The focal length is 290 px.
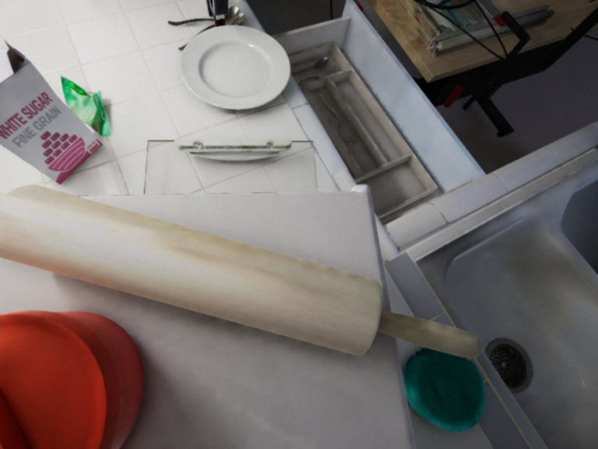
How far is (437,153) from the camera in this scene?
72.6 cm

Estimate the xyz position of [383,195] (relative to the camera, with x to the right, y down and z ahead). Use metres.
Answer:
(0.215, -0.074, 0.733)

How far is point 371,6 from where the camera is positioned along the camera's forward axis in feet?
3.033

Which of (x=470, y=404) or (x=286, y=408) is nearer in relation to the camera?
(x=286, y=408)

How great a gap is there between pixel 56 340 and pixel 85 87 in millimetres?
543

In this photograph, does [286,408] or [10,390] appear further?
[286,408]

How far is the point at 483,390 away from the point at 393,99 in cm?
69.2

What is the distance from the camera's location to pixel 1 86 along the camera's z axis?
331mm

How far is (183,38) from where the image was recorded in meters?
0.598

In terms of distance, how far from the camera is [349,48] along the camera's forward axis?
0.869m

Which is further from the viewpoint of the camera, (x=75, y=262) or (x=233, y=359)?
(x=233, y=359)

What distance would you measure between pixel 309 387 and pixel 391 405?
0.067 meters

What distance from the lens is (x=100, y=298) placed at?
23.3cm

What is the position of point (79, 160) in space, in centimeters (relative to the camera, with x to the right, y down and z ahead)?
(-36.2, -10.6, 47.4)

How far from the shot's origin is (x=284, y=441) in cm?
21.4

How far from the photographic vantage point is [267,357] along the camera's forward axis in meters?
0.231

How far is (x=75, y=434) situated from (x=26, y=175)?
0.482 m
